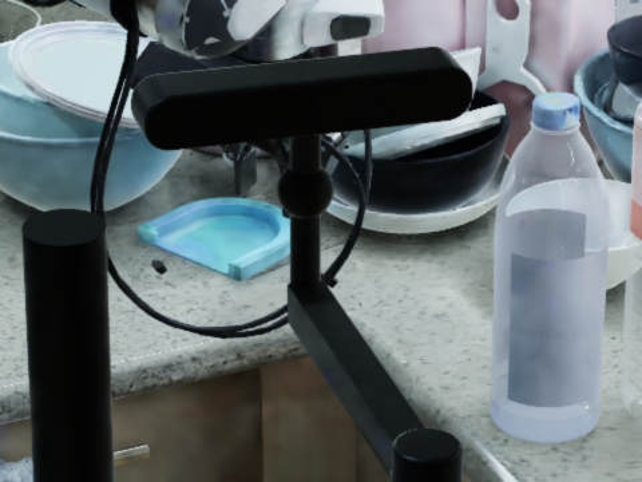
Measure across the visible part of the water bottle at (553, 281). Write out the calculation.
Real span ≈ 7.9 cm
Edge pixels: (493, 280), (605, 283)
Span in pixels = √((605 − 493)² + (283 − 280)²) = 112 px
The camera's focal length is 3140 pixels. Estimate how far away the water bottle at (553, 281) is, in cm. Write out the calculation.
Depth = focal length × real span ÷ span in pixels = 3140 × 7.9 ÷ 112 = 221.5 cm
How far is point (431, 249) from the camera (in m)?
2.542
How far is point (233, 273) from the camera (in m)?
2.496
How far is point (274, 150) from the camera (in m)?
2.296
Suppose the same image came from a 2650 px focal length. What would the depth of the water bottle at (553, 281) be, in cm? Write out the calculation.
Depth = focal length × real span ÷ span in pixels = 2650 × 7.9 ÷ 112 = 186.9 cm
